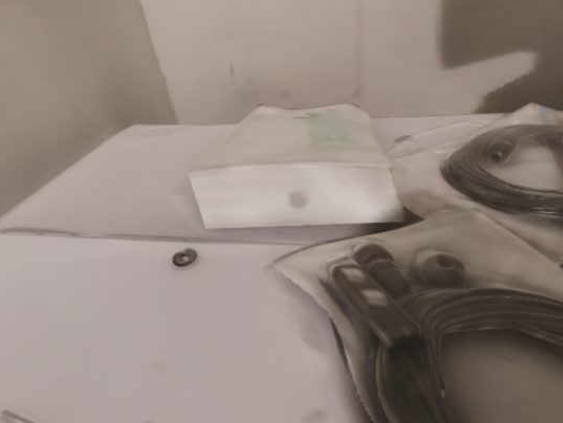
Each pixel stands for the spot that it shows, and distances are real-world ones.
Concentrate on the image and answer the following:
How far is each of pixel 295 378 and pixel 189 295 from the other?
0.044 meters

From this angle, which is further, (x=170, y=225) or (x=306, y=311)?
(x=170, y=225)

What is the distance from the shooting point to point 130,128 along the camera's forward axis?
10.75 inches

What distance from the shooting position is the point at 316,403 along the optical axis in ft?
0.287

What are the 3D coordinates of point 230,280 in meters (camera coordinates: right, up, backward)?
(-0.017, -0.023, -0.122)

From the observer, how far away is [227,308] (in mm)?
112

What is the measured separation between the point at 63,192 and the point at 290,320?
0.149 meters

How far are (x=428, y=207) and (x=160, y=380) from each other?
0.110 metres

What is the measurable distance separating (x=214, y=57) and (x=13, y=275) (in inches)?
10.31

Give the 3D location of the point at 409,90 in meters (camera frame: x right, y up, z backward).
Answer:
(0.117, 0.112, -0.319)

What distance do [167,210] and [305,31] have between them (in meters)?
0.223

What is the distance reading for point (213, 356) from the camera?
0.328 ft

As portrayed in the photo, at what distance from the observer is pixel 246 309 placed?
0.366 ft

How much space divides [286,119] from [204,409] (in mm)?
174

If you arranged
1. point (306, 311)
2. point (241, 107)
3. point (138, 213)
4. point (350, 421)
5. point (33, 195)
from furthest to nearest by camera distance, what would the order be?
1. point (241, 107)
2. point (33, 195)
3. point (138, 213)
4. point (306, 311)
5. point (350, 421)

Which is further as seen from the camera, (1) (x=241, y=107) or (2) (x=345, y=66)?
(1) (x=241, y=107)

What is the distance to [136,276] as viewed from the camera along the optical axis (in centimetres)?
12.6

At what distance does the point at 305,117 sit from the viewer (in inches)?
8.80

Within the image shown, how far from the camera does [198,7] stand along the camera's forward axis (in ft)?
0.999

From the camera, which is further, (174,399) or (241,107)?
(241,107)

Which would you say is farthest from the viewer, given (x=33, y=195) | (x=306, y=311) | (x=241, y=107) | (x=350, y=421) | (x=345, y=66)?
(x=241, y=107)

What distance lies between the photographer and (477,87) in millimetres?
308

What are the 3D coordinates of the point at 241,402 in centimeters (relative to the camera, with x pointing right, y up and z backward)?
(-0.9, -4.5, -8.9)
